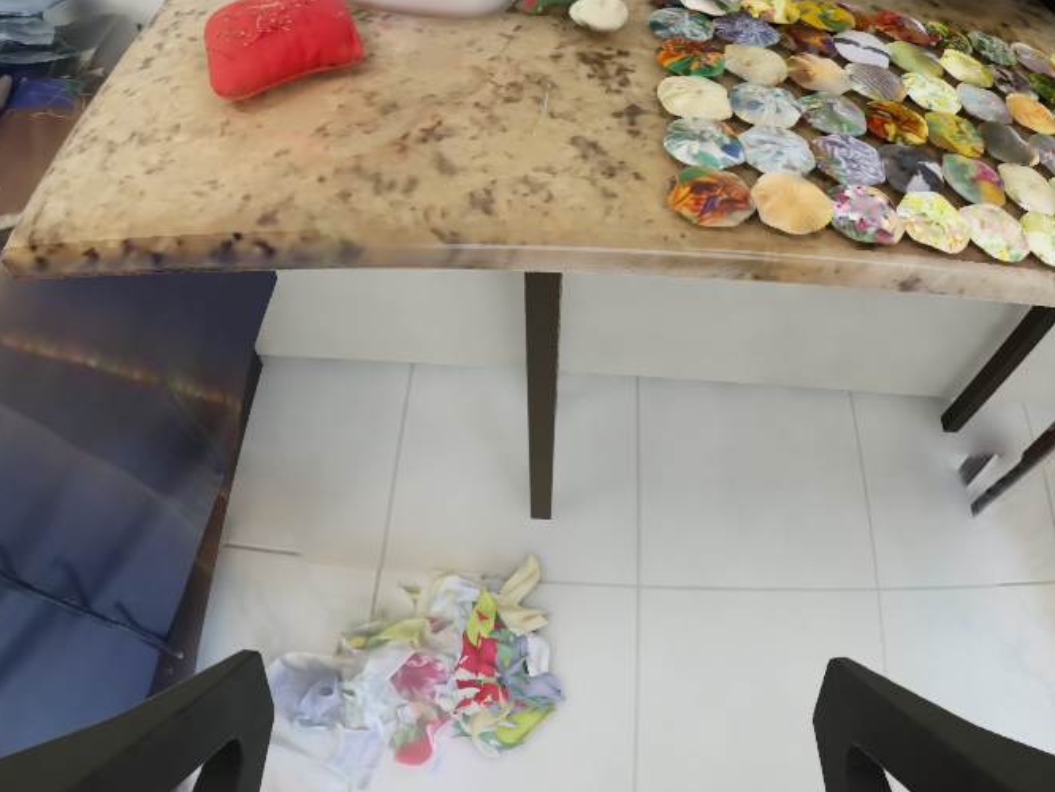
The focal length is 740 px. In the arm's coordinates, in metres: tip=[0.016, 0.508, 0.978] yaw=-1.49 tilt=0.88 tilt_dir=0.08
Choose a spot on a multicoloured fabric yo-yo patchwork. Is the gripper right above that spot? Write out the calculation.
Multicoloured fabric yo-yo patchwork: at (992, 228)
Where the gripper would land: (540, 781)
Gap right in the picture ≈ 0.205 m
Gap up in the picture ≈ 0.202 m
Picture right, in the arm's axes = (cos(yaw), sin(yaw)) = (cos(-1.49), sin(-1.49)) = (0.081, -0.997)
Picture up, in the arm's axes = (-sin(yaw), cos(yaw)) = (0.997, 0.081)
Move = gap right × picture right + gap up × picture up = 0.205 × (0.081, -0.997) + 0.202 × (0.997, 0.081) = (0.218, -0.188) m
Target = tip + move = (0.016, 0.508) + (0.218, -0.188) = (0.234, 0.320) m
Distance to move = √(0.218² + (-0.188)²) = 0.288 m
Lined up (within 0.02 m)? 0.288 ≥ 0.02, so no
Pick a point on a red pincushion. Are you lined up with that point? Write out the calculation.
Red pincushion: at (263, 41)
Where the gripper would land: (540, 781)
Gap right in the picture ≈ -0.141 m
Gap up in the picture ≈ 0.302 m
Picture right, in the arm's axes = (cos(yaw), sin(yaw)) = (cos(-1.49), sin(-1.49)) = (0.081, -0.997)
Picture up, in the arm's axes = (-sin(yaw), cos(yaw)) = (0.997, 0.081)
Move = gap right × picture right + gap up × picture up = -0.141 × (0.081, -0.997) + 0.302 × (0.997, 0.081) = (0.290, 0.165) m
Target = tip + move = (0.016, 0.508) + (0.290, 0.165) = (0.306, 0.673) m
Distance to move = √(0.290² + 0.165²) = 0.334 m
Lined up (within 0.02 m)? 0.334 ≥ 0.02, so no
